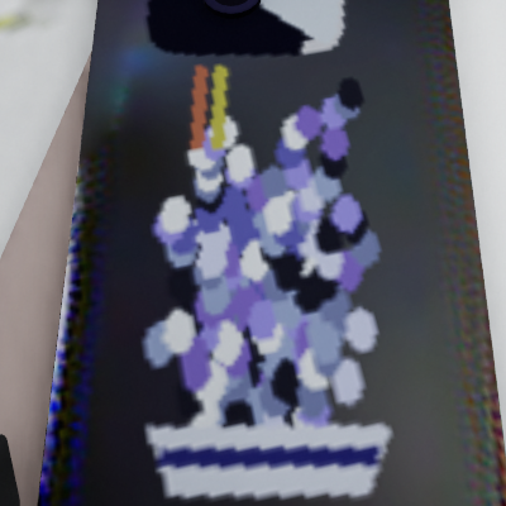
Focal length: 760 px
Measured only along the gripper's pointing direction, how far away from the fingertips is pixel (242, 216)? 4.8 centimeters
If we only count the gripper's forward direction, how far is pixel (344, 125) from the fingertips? 6.4 centimeters
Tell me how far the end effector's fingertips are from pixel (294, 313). 3.4 centimeters
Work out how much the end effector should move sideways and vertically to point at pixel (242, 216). 1.4 centimeters left / 1.7 centimeters up
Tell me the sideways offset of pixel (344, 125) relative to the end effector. 0.5 centimeters right
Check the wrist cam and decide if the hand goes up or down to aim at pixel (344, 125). up
